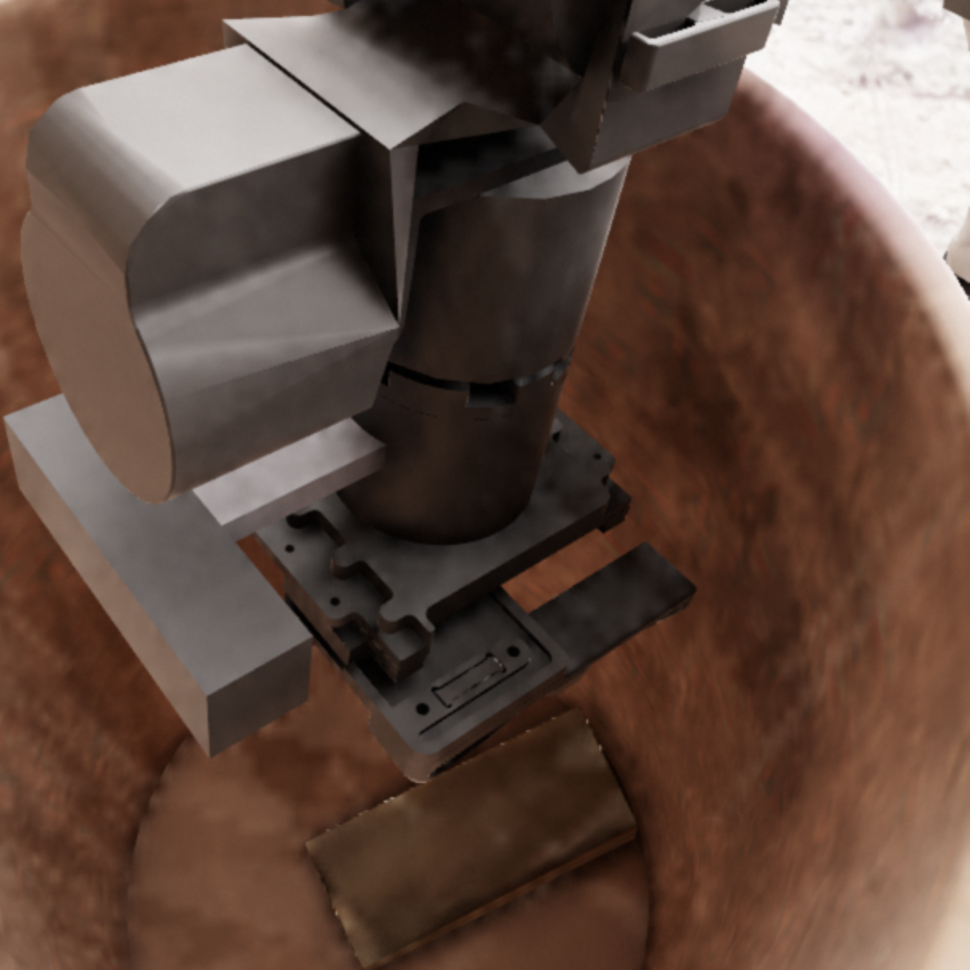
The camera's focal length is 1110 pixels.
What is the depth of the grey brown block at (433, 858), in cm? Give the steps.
Physical size ~ 14.8 cm
Edge pixels: (334, 908), (611, 769)
Size in pixels = sqrt((611 - 334)**2 + (908 - 769)**2) = 310 px
Distance = focal length * physical size / size in pixels = 1110 * 14.8 / 310 = 53.0 cm
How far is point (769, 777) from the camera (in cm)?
31.6
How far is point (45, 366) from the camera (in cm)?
39.3
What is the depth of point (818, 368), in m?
0.249
